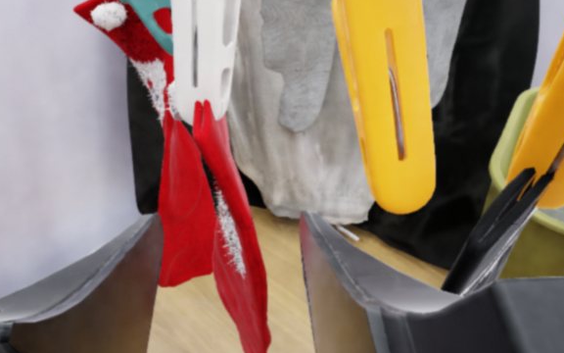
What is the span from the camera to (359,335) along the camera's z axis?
7.6cm

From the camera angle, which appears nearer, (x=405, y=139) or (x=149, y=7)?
(x=405, y=139)

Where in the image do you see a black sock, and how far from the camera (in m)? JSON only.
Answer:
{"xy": [513, 217], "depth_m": 0.091}

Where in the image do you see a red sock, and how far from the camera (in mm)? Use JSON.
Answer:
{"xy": [239, 265], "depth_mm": 185}

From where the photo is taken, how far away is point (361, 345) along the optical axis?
0.075 metres

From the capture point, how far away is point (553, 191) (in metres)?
0.102

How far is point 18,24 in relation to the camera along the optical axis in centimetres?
42.9

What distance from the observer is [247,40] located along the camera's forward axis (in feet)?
1.526

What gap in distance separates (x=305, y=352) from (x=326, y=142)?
236 mm

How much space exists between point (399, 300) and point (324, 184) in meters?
0.496

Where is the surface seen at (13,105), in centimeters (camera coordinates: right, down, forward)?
(-27.8, -7.3, 45.9)

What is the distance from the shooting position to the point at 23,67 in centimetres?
45.1

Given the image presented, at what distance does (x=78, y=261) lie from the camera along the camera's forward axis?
0.102 metres

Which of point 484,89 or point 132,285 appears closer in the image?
point 132,285

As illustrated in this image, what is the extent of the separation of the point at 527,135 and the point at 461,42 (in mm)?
502

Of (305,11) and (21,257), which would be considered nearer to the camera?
(305,11)

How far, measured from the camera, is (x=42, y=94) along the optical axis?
1.564ft

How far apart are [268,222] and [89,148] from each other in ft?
0.814

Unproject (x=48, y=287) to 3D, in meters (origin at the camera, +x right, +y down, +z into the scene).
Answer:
(-0.045, 0.022, 0.086)
